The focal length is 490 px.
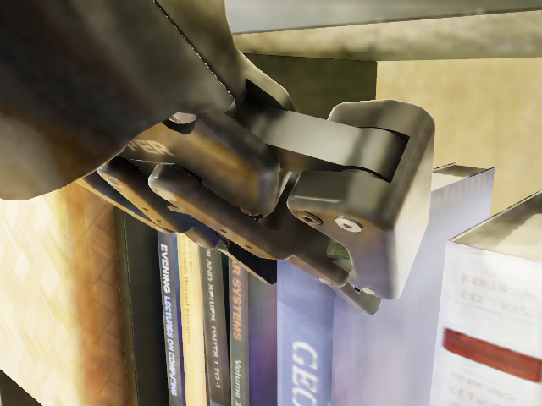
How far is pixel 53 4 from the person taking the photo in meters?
0.07

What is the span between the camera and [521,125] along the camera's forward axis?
0.56 metres

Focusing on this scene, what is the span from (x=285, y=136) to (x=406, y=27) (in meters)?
0.16

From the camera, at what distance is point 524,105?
54.9cm

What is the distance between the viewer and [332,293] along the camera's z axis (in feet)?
0.60

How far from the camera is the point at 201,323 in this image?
0.39m

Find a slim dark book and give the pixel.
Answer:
(175,354)

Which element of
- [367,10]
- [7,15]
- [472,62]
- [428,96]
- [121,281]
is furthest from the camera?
[428,96]

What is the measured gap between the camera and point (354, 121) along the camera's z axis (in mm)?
100

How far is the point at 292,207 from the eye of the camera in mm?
100

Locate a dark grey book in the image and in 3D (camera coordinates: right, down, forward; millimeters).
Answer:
(219, 349), at (-40, 114, 379)

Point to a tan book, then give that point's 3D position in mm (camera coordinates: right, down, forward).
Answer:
(196, 324), at (-60, 98, 394)

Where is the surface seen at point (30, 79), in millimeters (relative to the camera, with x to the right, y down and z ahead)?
(-37, -19, 75)

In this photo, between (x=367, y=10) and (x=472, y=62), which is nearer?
(x=367, y=10)

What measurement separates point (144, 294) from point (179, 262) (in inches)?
1.92

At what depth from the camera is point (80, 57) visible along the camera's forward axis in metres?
0.08

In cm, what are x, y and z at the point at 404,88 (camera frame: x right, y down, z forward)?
(17.5, -15.1, 63.9)

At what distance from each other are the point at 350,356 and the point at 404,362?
0.208 ft

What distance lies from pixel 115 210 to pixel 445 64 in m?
0.43

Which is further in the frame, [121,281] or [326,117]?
[326,117]
